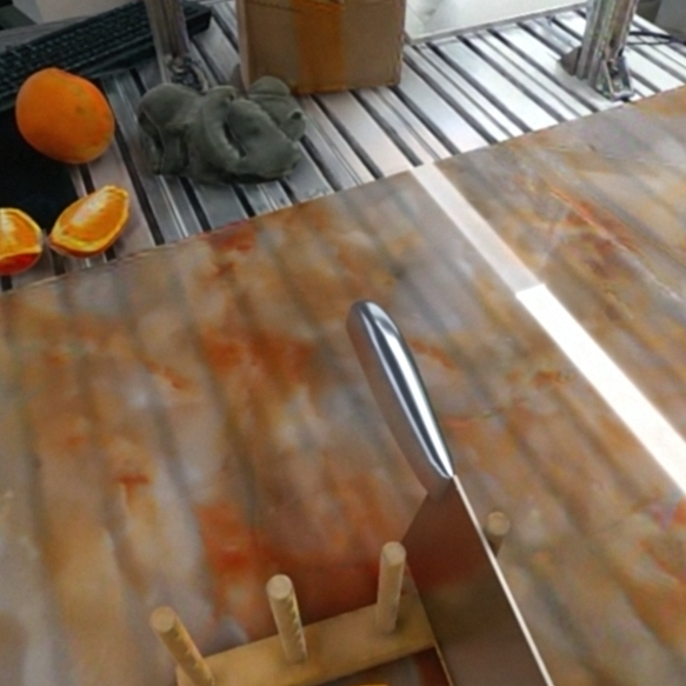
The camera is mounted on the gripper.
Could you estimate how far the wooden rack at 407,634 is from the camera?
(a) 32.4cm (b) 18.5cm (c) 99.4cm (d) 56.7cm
(a) 32.4cm
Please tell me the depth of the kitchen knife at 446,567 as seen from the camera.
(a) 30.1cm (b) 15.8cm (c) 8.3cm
(a) 30.1cm
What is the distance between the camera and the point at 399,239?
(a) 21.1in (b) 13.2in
(a) 21.1in
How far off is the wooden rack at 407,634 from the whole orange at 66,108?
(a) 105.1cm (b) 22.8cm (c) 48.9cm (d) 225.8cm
(c) 48.9cm
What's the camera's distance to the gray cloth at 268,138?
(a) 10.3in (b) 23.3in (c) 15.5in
(b) 23.3in
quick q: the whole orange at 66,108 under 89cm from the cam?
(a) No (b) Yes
(b) Yes
